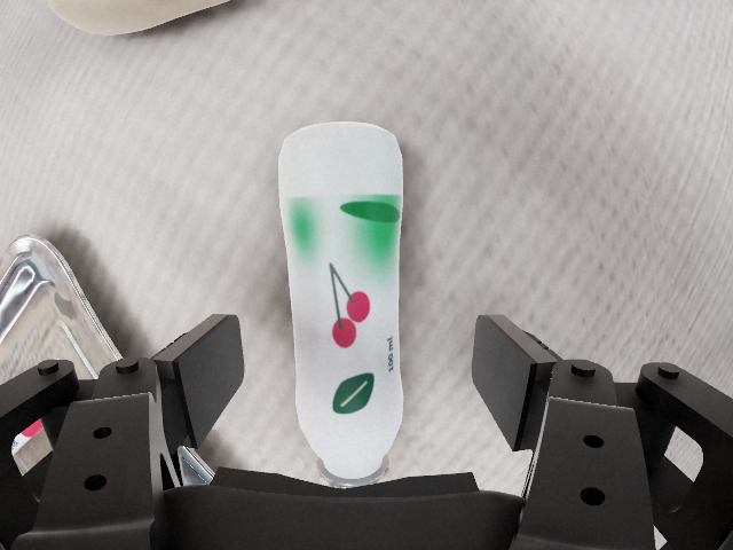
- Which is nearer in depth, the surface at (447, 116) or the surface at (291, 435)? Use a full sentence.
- From the camera's viewpoint, the closer of the surface at (447, 116) and the surface at (291, 435) is the surface at (447, 116).
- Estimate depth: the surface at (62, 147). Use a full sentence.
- From the viewpoint of this photo, the surface at (62, 147) is 11.5 cm away.
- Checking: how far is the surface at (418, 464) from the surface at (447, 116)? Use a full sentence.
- The real-world distance between the surface at (418, 464) and the surface at (447, 116) is approximately 14.3 cm.
